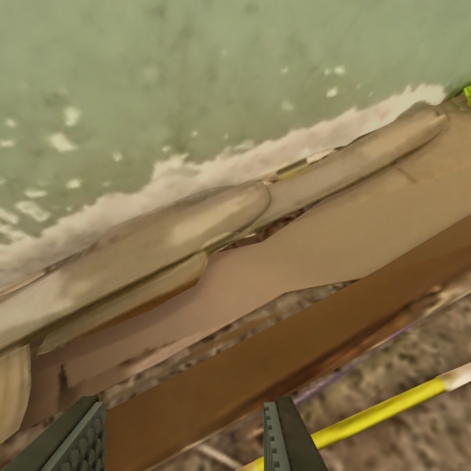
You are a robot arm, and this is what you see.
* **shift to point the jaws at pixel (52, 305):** left 7.2 cm; up 2.3 cm
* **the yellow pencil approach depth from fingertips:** 3.5 cm
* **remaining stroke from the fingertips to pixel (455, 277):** 6.3 cm
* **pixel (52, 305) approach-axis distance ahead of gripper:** 6.4 cm
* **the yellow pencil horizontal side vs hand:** right
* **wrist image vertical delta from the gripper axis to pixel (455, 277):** up 3.6 cm
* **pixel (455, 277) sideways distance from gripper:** right 11.6 cm
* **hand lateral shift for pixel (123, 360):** left 4.1 cm
